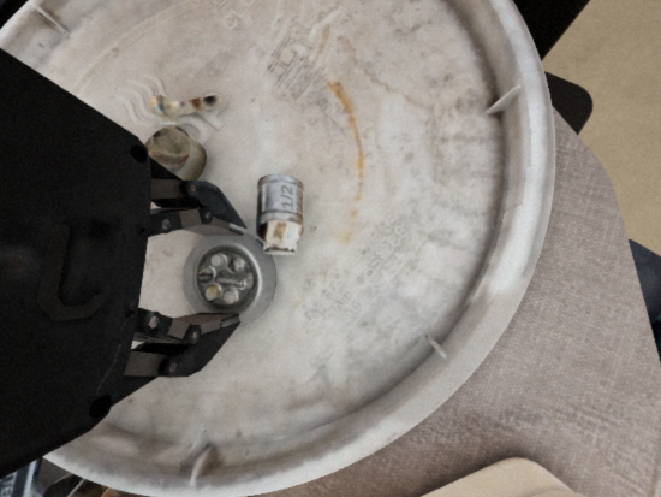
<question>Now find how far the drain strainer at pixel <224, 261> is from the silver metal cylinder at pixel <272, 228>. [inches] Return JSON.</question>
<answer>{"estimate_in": 2.1}</answer>
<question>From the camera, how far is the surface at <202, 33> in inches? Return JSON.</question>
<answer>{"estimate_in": 7.9}</answer>
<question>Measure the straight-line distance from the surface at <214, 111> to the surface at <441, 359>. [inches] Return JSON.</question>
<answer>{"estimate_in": 9.5}</answer>
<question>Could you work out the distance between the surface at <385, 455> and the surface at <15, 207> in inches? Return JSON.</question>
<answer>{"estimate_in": 7.8}</answer>
